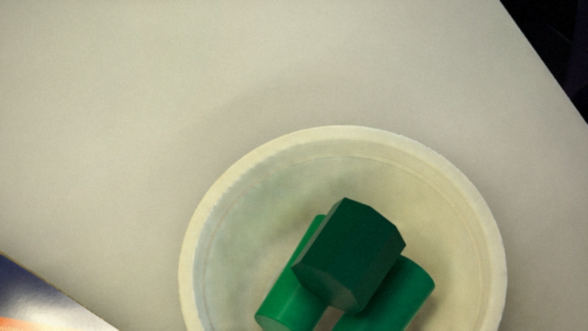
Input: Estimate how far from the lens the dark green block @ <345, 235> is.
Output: 101.0 centimetres
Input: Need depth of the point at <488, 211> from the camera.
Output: 102.2 centimetres
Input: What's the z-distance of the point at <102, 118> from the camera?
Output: 111.6 centimetres
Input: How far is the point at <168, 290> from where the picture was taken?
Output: 107.4 centimetres
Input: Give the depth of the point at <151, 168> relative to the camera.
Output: 110.3 centimetres
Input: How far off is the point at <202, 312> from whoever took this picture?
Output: 100.9 centimetres
